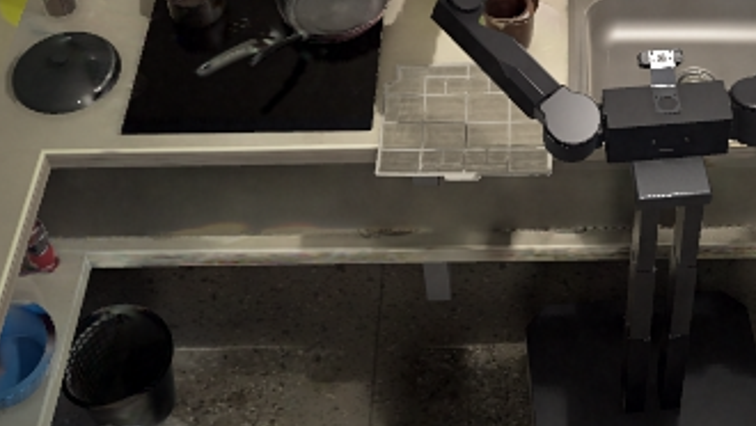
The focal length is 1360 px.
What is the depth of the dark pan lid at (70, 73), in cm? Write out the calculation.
Actual size ~ 25.4 cm
Edges: (12, 73), (118, 73)
Size in the image = 118 - 12 = 106 px
Distance = focal length * actual size / size in the image = 1360 * 25.4 / 106 = 325.9 cm
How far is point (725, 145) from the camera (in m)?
2.86
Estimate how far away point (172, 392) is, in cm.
369.2
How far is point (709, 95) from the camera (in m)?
2.84
